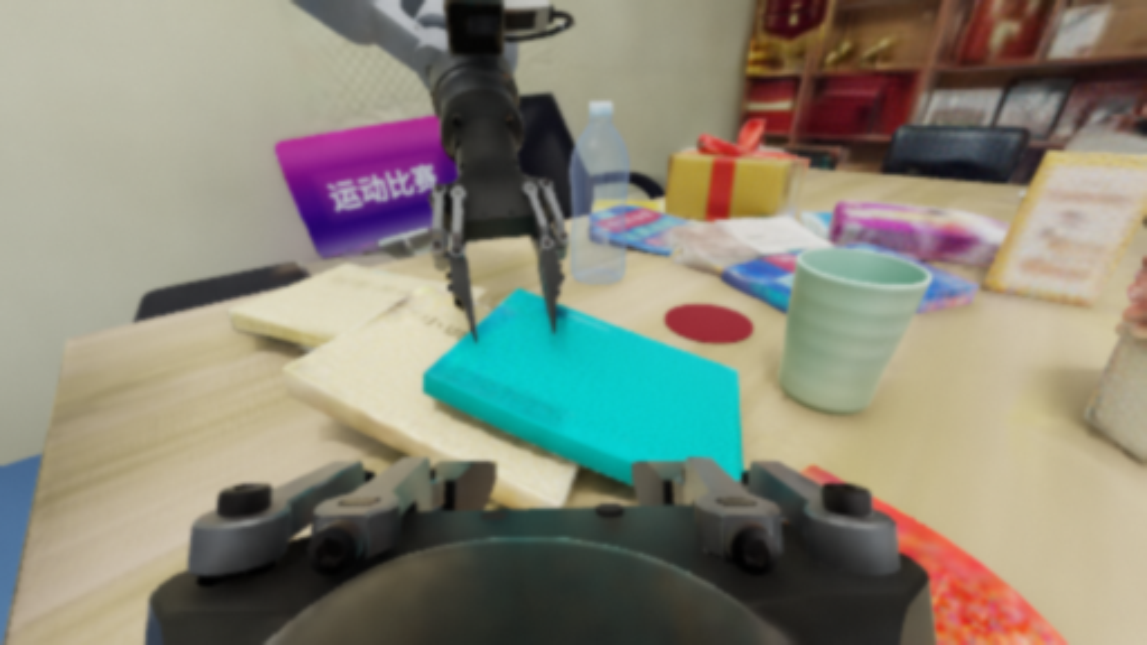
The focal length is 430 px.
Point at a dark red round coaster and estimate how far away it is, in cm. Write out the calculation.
Location: (704, 321)
Edges: (665, 324), (752, 324)
Size in pixels = 752 - 665 = 87 px
Actual size ~ 9.1 cm
Depth = focal length * actual size / size in pixels = 430 * 9.1 / 87 = 45.0 cm
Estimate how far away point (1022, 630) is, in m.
0.16
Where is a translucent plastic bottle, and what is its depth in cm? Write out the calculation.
Location: (605, 193)
Edges: (599, 114), (599, 284)
Size in pixels = 284 - 114 = 170 px
Actual size ~ 19.8 cm
Depth = focal length * actual size / size in pixels = 430 * 19.8 / 170 = 50.1 cm
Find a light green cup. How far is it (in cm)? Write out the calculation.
Location: (823, 350)
Edges: (837, 416), (867, 251)
Size in pixels = sqrt((867 - 837)**2 + (416 - 251)**2) = 168 px
Actual size ~ 12.7 cm
Depth = focal length * actual size / size in pixels = 430 * 12.7 / 168 = 32.5 cm
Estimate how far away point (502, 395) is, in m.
0.25
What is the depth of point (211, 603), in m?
0.05
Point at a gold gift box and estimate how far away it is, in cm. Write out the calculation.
Location: (760, 182)
Edges: (667, 174), (808, 167)
Size in pixels = sqrt((808 - 667)**2 + (174 - 167)**2) = 141 px
Actual size ~ 24.8 cm
Depth = focal length * actual size / size in pixels = 430 * 24.8 / 141 = 75.6 cm
